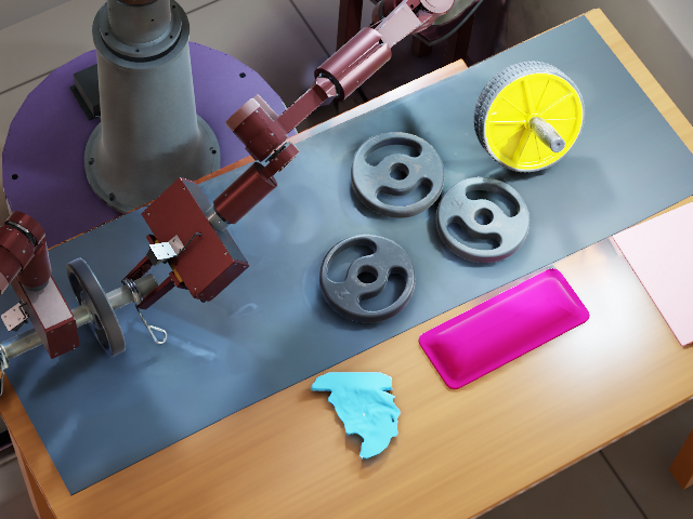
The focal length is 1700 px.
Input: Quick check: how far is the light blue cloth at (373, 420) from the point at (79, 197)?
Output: ~0.92 metres
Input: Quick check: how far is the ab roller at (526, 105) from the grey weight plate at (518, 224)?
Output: ~0.18 metres
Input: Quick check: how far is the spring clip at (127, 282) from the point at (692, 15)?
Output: ~1.10 metres
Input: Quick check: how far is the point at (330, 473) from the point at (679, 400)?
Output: ~0.53 metres
